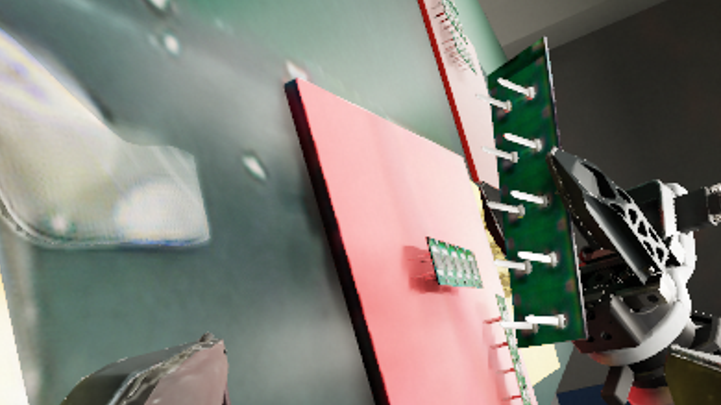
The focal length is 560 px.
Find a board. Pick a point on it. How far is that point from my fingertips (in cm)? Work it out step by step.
Where the fingertips would meet: pixel (441, 354), depth ≈ 10.5 cm
Board: pixel (529, 208), depth ≈ 28.4 cm
Forward = object depth - fingertip depth = 28.4 - 10.5 = 17.9 cm
Right of the fingertips ≈ 6.1 cm
Down from the fingertips ≈ -4.6 cm
Total distance = √(forward² + right² + down²) = √(17.9² + 6.1² + (-4.6)²) = 19.5 cm
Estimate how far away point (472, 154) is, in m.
0.921
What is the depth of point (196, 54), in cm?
29.8
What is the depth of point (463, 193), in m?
0.764
